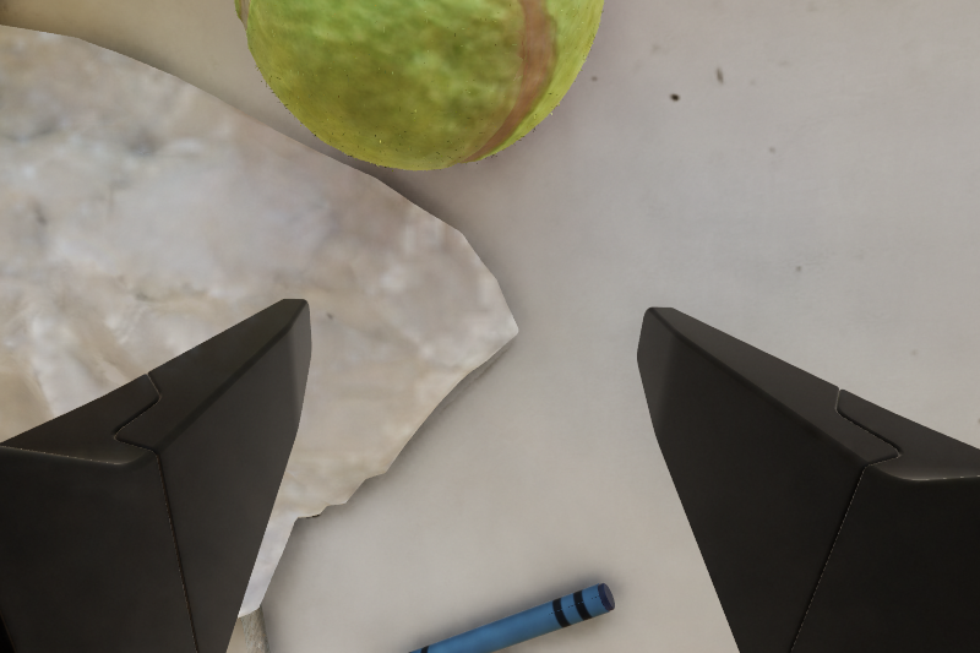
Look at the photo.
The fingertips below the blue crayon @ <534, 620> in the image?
no
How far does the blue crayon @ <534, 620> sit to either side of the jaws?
right: 22 mm
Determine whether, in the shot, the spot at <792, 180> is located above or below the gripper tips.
above
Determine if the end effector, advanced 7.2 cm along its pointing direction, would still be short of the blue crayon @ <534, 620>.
no
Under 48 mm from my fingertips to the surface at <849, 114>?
no
